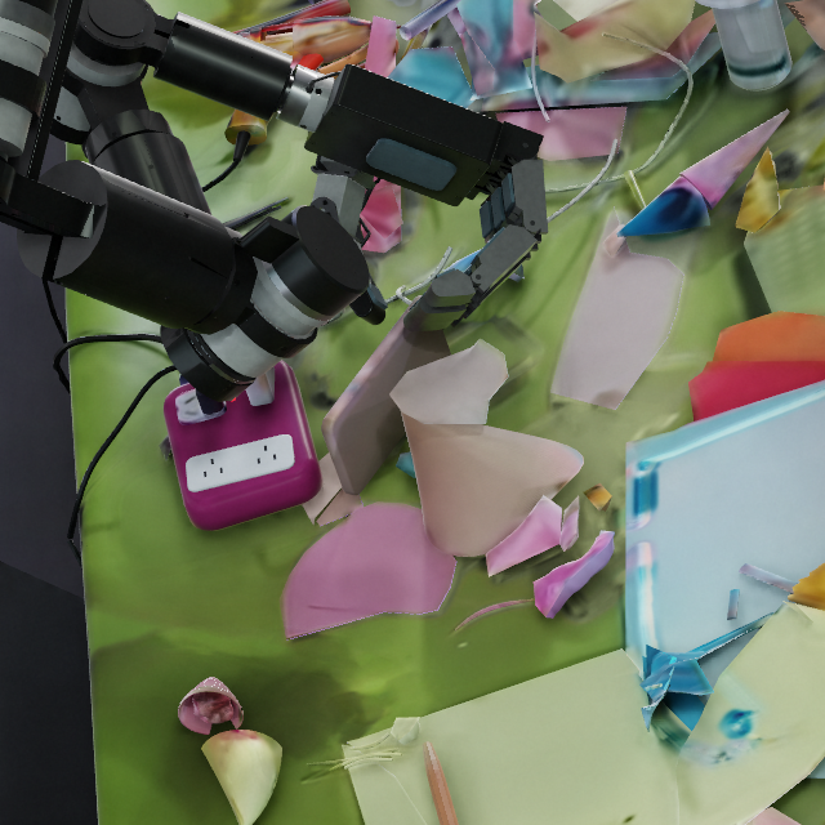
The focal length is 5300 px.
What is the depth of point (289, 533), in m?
3.82
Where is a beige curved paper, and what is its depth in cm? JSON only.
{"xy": [451, 445], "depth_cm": 374.2}
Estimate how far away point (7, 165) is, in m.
3.39
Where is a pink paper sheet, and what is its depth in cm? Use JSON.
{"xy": [366, 575], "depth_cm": 376.7}
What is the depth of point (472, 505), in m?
3.76
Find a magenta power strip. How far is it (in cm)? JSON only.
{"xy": [281, 458], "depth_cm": 383.0}
